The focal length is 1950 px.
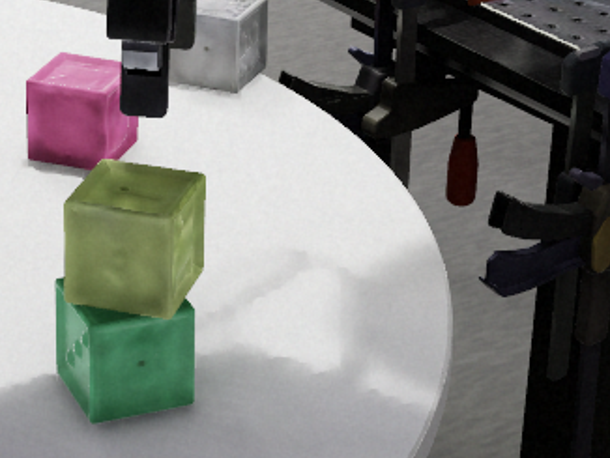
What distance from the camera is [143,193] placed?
0.921 m

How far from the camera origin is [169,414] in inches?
37.27

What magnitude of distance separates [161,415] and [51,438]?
5.6 cm

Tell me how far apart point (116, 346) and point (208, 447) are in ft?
0.211

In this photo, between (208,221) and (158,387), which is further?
(208,221)

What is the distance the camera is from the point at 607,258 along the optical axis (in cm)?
127.1

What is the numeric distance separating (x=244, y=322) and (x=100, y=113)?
0.210m

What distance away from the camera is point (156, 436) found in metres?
0.928

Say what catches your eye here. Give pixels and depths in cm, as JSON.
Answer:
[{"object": "olive green block", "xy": [135, 251], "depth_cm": 91.0}]

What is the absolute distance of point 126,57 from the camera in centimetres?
85.5

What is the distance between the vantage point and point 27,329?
1015 millimetres

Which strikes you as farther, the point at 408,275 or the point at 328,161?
the point at 328,161

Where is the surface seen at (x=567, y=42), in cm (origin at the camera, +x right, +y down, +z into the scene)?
(18.2, -12.9, 134.8)

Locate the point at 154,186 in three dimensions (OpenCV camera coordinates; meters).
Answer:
(-0.072, -0.021, 0.932)

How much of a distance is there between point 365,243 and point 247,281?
8.4cm

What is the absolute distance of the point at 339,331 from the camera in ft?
3.369

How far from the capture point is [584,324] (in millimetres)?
1301

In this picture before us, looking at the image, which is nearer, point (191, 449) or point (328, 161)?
point (191, 449)
